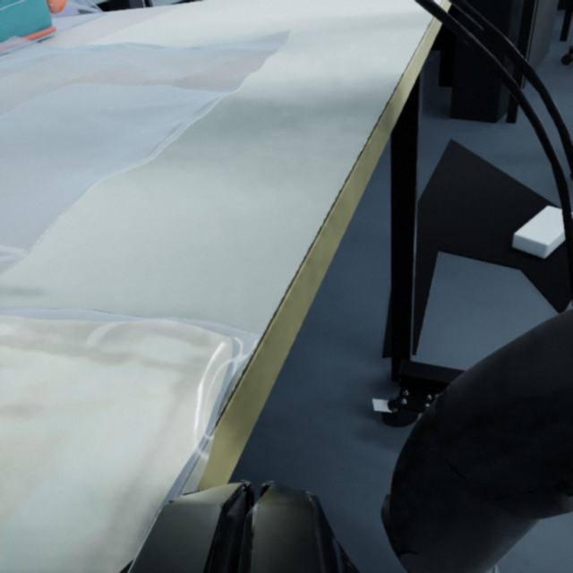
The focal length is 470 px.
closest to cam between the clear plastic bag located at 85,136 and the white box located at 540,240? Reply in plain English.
That's the clear plastic bag.
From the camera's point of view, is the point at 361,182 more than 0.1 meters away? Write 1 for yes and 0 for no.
1
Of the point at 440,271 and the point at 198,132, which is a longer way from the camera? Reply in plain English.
The point at 440,271 is the more distant one.
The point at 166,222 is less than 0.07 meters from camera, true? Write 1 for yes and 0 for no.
0
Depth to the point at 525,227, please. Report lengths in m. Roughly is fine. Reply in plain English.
Estimated at 1.4 meters.
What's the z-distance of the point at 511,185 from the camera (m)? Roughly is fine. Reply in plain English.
It's about 1.6 meters away.
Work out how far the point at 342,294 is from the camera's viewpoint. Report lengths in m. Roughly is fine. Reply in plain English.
Depth: 1.3 meters.
